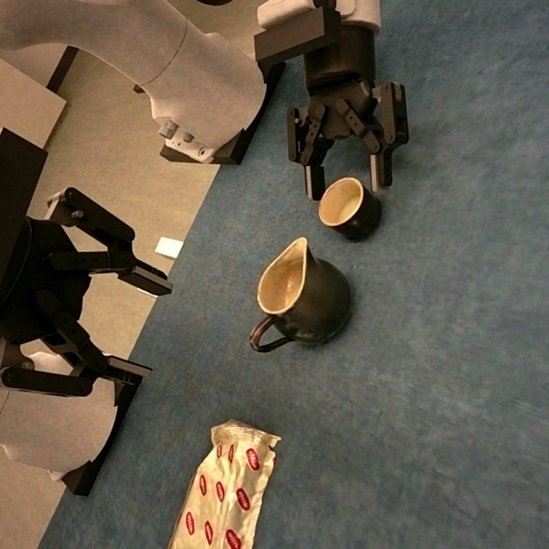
Question: From where this photo was taken, how far away is the black pitcher @ (315, 289) in inches? Answer in a sentence.
Answer: It's about 21.4 inches away.

Question: The small black cup @ (353, 222) from the black pitcher @ (315, 289), distance in inches? Answer in a sentence.
Answer: I'd say 3.4 inches.

Question: Judging by depth only, is the spot at pixel (355, 526) nearer to the viewer than the small black cup @ (353, 222)? Write 1 for yes and 0 for no.
Answer: 1

Question: Depth reading at the spot at pixel (224, 457) in inches? Tell me briefly.
Answer: Maybe 23.1 inches.

